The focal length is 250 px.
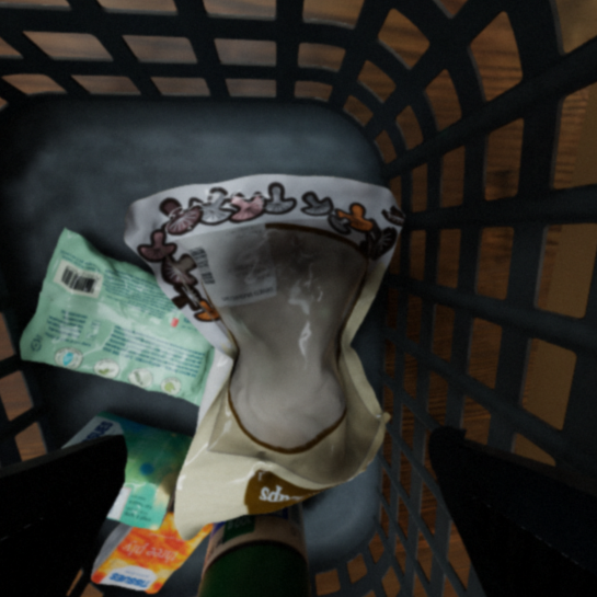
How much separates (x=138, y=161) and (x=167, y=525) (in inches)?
9.61

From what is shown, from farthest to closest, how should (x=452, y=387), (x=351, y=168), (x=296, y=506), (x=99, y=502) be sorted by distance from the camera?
(x=296, y=506) > (x=351, y=168) > (x=452, y=387) > (x=99, y=502)

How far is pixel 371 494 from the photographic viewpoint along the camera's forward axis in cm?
22.6

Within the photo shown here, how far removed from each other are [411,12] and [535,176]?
0.07 meters

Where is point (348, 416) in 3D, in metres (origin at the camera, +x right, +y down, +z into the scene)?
(0.030, 0.067, 0.147)

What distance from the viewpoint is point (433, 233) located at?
0.395 feet

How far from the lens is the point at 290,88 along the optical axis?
129 millimetres

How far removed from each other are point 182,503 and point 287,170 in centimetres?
20.7

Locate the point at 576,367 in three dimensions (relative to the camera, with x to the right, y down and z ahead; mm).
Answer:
(80, 19, 70)

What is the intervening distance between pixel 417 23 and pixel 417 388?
16.2cm

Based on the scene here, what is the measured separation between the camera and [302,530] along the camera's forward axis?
0.18 m

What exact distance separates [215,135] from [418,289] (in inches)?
6.02

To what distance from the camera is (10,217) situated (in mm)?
154

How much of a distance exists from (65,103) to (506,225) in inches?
8.60

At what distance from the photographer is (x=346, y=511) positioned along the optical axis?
0.24 m

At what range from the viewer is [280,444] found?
0.14 meters

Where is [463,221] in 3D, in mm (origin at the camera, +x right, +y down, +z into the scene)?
(68, -32, 101)

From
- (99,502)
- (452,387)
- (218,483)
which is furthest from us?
(218,483)

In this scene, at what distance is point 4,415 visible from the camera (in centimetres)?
15.3

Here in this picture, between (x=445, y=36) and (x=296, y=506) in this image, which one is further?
(x=296, y=506)

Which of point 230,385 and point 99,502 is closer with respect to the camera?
point 99,502

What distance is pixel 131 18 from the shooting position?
90 mm

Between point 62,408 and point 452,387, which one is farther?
point 62,408
